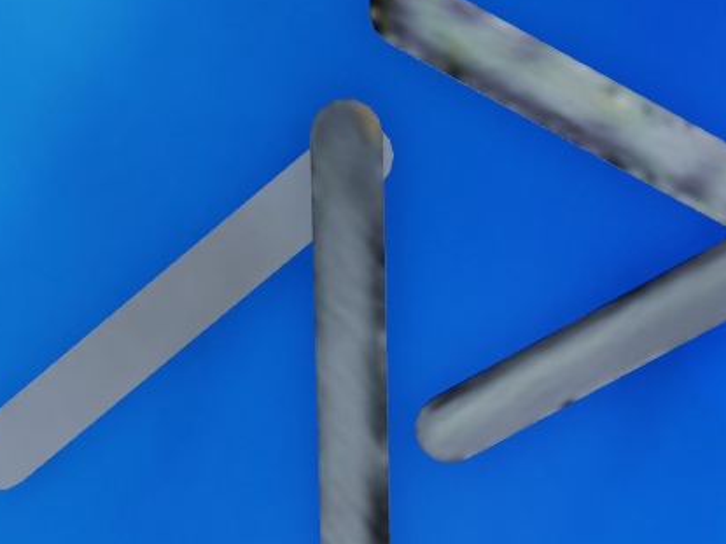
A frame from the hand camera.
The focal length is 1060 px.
Estimate the distance between the camera and the grey strip located at 364,457. Round it.
0.20 m
Is point 49,179 less than 0.1 m out from the lens? Write 1 for yes and 0 for no.
0
So how far away from us is point 658,224 in this picture? Round it.
0.19 m
Give the depth of point 324,282 relative to the camera. Round it.
0.19 m
what depth is point 163,467 at
Round it.
0.20 m
Point 81,460 is how far from the camera? Round it.
0.20 m
Guess how far point 707,62 is from the lens. Round it.
0.19 m
What's the depth of point 265,203 in this frame? Round it.
0.19 m
